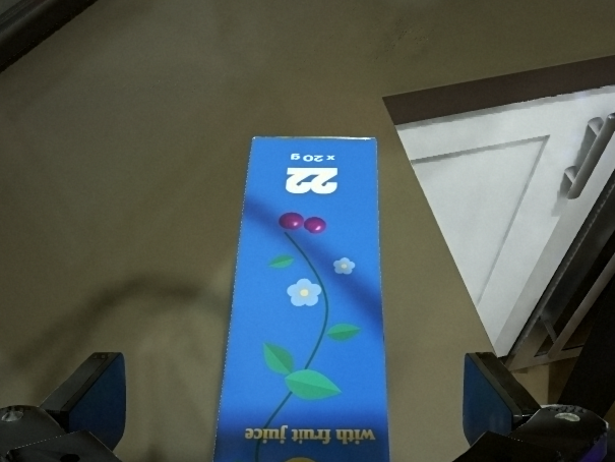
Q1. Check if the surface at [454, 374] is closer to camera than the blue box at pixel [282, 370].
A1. no

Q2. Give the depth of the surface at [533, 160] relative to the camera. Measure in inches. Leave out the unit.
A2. 26.8

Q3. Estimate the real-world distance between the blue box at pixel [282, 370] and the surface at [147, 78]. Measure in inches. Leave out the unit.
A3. 16.7

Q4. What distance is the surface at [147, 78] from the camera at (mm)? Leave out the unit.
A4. 558

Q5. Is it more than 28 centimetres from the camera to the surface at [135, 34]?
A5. yes

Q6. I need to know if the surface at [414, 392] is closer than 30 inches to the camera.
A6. yes

